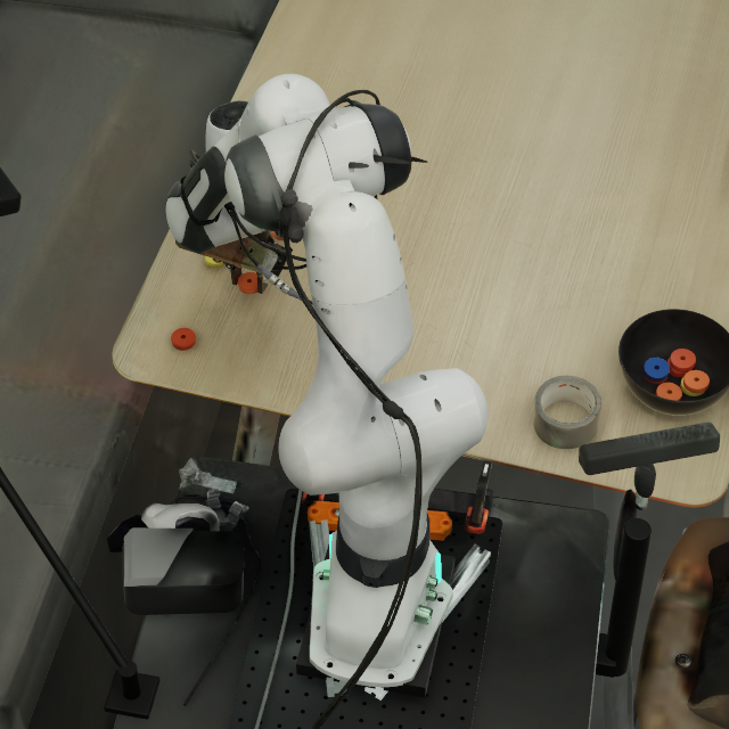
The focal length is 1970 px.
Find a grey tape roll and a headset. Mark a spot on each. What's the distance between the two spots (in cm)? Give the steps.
Grey tape roll: pixel (563, 390), depth ≈ 279.1 cm
Headset: pixel (204, 551), depth ≈ 261.4 cm
Difference in the image plane ≈ 53.9 cm
Depth difference = 279.1 - 261.4 = 17.7 cm
Straight-line distance = √(difference in the image plane² + depth difference²) = √(53.9² + 17.7²) = 56.7 cm
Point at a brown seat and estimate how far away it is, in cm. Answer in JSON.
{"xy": [669, 636], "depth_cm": 286.2}
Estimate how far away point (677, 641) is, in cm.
285.5
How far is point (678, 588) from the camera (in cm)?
291.4
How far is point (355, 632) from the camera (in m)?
2.47
